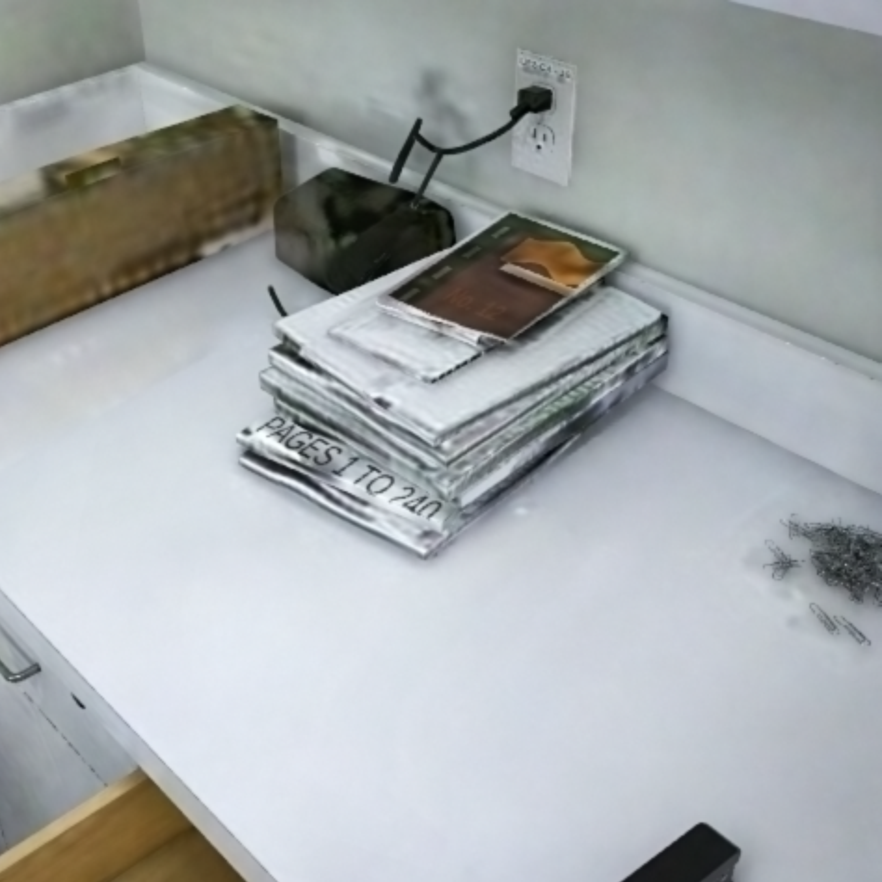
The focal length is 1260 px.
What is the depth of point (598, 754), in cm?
82.4
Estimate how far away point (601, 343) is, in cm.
106.5
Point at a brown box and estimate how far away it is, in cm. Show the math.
Pixel: (51, 237)
Endpoints: (61, 160), (113, 297)
Span in pixels = √((113 - 61)² + (297 - 160)²) = 147 px
True span ≈ 15.3 cm
Distance from the camera = focal length × true span / span in pixels = 1260 × 15.3 / 147 = 131.1 cm
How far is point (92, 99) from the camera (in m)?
1.641
